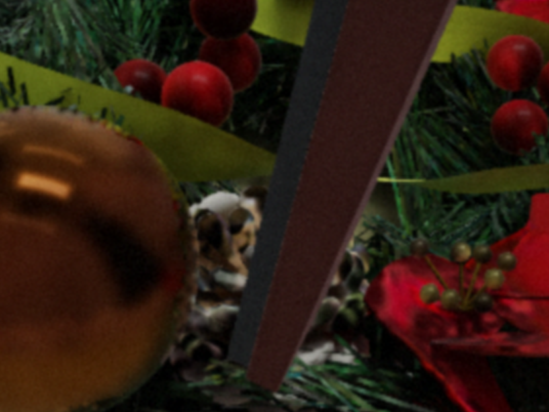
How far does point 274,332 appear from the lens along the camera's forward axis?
0.09 m

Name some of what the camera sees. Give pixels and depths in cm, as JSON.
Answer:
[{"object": "shiny bronze ball ornament", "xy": [38, 217], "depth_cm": 9.7}]

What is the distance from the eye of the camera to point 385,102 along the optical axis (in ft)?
0.23

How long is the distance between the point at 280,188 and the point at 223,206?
73 millimetres

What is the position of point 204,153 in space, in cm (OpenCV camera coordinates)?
(-1.5, -1.1, 16.5)

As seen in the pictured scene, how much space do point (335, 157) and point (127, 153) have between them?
0.04 m

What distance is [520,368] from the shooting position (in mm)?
151

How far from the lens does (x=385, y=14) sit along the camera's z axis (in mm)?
66

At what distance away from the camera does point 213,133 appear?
0.527 feet

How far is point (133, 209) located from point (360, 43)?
0.05 metres

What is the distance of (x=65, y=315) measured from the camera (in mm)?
98

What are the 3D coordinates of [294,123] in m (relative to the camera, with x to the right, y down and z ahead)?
(0.002, -0.008, 0.076)

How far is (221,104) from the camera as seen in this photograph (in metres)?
0.17

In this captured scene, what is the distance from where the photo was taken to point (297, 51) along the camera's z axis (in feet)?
0.93
